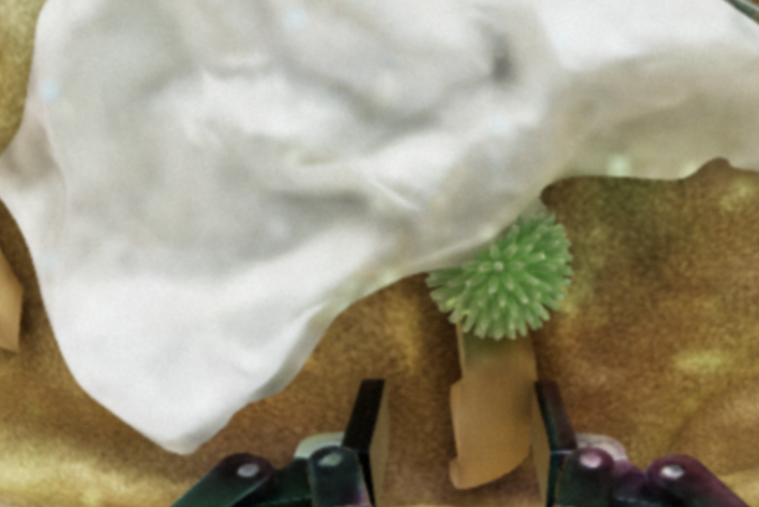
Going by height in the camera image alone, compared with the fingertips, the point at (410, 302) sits higher.
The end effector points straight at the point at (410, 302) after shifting 1 centimeter left and 3 centimeters up.
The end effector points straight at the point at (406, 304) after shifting 2 centimeters left and 3 centimeters up.
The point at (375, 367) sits 3 centimeters from the gripper's fingertips.
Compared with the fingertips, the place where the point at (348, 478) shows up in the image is lower.
